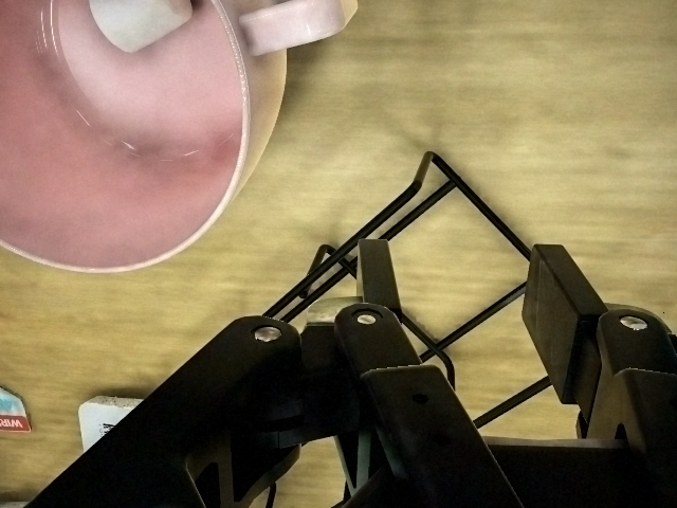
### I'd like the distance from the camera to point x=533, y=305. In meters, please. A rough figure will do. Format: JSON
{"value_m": 0.16}

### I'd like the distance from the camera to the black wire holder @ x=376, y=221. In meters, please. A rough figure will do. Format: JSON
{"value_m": 0.25}

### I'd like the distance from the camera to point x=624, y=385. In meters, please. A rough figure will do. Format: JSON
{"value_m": 0.10}

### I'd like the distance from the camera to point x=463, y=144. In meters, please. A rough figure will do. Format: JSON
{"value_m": 0.28}

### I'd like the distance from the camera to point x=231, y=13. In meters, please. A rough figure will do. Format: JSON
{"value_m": 0.19}

